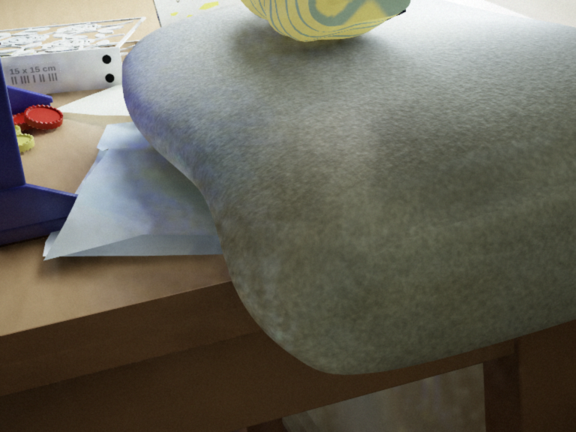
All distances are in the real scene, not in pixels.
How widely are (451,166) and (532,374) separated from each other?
230 millimetres

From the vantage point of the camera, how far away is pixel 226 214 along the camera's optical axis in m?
0.618

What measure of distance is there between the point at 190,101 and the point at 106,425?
0.200 metres

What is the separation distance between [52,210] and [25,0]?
74.1cm

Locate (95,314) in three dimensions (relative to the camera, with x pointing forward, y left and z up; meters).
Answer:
(0.651, 0.105, -0.054)

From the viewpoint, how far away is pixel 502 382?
803mm

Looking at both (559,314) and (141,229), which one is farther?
(141,229)

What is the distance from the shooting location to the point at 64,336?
0.650 m

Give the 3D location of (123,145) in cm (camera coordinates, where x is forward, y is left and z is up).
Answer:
(87.0, 11.9, 5.1)

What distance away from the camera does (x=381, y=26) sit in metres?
0.784

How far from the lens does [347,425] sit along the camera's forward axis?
162.3 cm

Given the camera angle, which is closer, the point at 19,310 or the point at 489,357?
the point at 19,310

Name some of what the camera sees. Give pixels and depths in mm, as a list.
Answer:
- red disc (37, 114): 960 mm

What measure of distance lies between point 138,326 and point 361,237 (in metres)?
0.153

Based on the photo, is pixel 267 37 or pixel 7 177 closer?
pixel 7 177

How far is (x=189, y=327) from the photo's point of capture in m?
0.672

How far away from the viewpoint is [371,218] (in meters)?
0.584

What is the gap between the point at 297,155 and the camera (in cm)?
62.2
